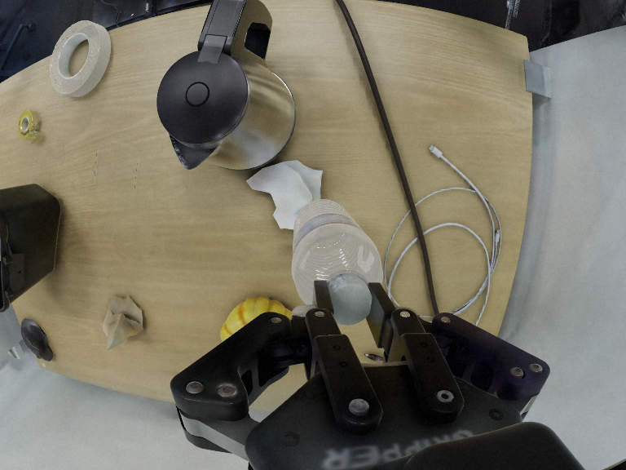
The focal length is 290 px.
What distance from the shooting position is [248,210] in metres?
0.414

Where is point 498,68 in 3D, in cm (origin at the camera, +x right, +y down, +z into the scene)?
(30.1, -26.9, 35.7)

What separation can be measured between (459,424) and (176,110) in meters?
0.250

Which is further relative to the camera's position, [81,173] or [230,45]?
[81,173]

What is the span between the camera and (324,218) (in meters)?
0.227

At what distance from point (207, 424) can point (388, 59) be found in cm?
44.2

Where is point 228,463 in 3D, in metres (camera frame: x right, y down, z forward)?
(-0.179, 0.485, 0.473)

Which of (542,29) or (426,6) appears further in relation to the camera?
(426,6)

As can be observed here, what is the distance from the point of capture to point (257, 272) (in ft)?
1.451

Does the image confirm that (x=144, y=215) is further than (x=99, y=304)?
No

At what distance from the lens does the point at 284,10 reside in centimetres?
33.3

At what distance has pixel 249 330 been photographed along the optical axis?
0.340ft

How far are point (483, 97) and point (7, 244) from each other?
75.4cm

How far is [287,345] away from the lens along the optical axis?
11.3 centimetres

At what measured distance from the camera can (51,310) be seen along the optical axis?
18.13 inches

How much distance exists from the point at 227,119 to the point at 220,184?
0.210 metres

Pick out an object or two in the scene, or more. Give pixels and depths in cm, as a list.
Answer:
- clear water bottle (329,244): 18.3 cm
- black cord (349,20): 31.8 cm
- white crumpled tissue (290,191): 38.5 cm
- large tape roll (63,55): 30.4 cm
- black computer mouse (33,343): 44.5 cm

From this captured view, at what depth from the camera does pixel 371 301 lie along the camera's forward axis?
0.509 feet
